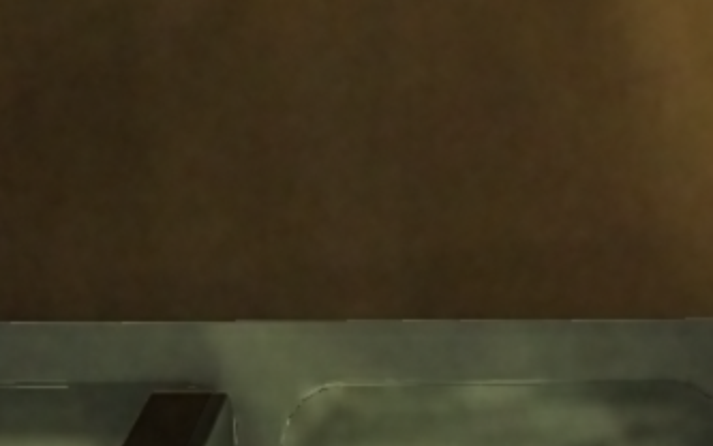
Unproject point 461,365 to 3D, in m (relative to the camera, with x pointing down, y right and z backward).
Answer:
(0.013, 0.009, -0.130)

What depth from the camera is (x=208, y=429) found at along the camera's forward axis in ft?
0.40

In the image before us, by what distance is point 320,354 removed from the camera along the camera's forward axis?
132 mm

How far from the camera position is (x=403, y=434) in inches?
5.42

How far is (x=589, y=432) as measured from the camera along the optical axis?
13.5 cm

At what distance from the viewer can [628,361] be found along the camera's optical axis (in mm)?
128

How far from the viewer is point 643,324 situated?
12.9cm

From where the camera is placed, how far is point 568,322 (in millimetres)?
130

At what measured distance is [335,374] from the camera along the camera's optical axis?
0.13 meters

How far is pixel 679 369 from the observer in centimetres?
12.7
